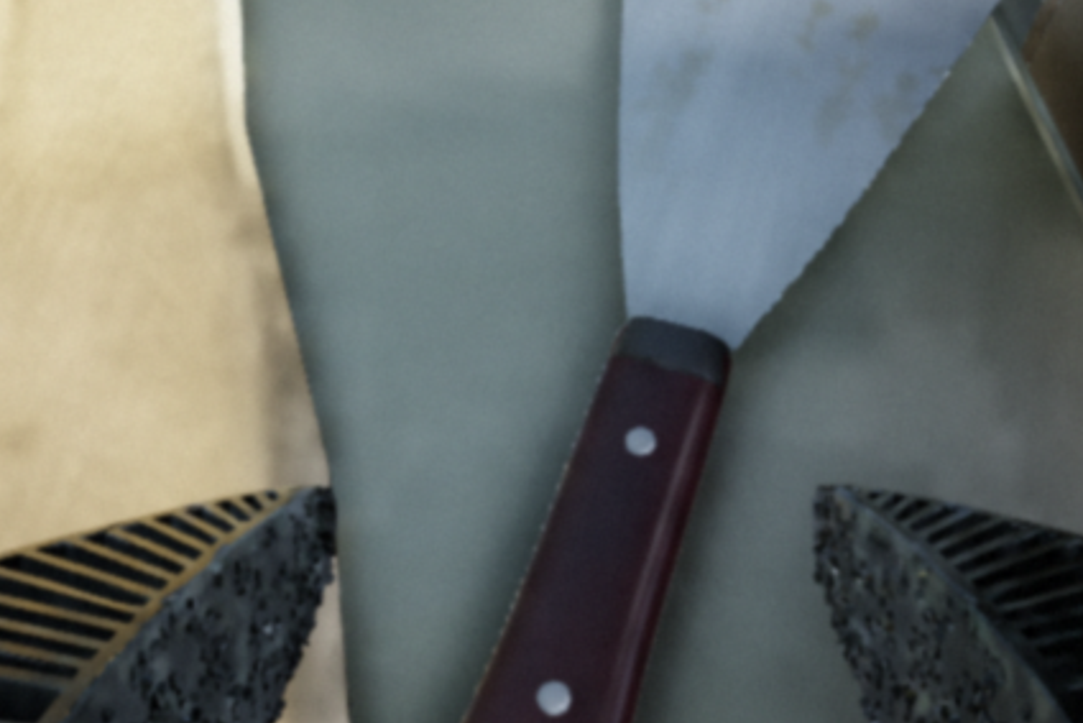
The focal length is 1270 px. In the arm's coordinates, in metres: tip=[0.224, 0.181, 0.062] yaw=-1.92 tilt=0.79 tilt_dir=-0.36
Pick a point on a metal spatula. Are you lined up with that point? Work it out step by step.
Metal spatula: pixel (734, 113)
Going straight down, the gripper lands at: (574, 569)
Gap right in the picture ≈ 0.027 m
Gap up in the picture ≈ 0.084 m
Picture right, in the arm's axes = (cos(yaw), sin(yaw)) = (cos(-1.92), sin(-1.92)) = (-0.342, -0.940)
Picture up, in the arm's axes = (-sin(yaw), cos(yaw)) = (0.940, -0.342)
Move = gap right · picture right + gap up · picture up = 0.027 · (-0.342, -0.940) + 0.084 · (0.940, -0.342) = (0.070, -0.054) m
Goal = tip + move = (0.224, 0.181) + (0.070, -0.054) = (0.294, 0.127) m
Length of the move = √(0.070² + (-0.054)²) = 0.088 m
Lined up (within 0.02 m)? 0.088 ≥ 0.02, so no
